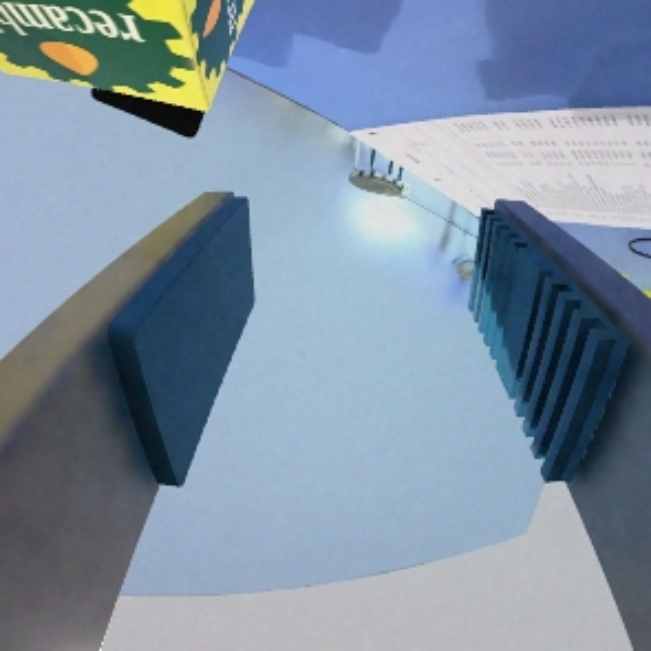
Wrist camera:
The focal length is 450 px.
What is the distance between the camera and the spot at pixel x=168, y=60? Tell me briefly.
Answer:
The depth at the spot at pixel x=168, y=60 is 95 mm.
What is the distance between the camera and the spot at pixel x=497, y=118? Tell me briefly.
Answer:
The depth at the spot at pixel x=497, y=118 is 224 mm.
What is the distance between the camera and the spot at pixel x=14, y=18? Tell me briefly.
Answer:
The depth at the spot at pixel x=14, y=18 is 76 mm.
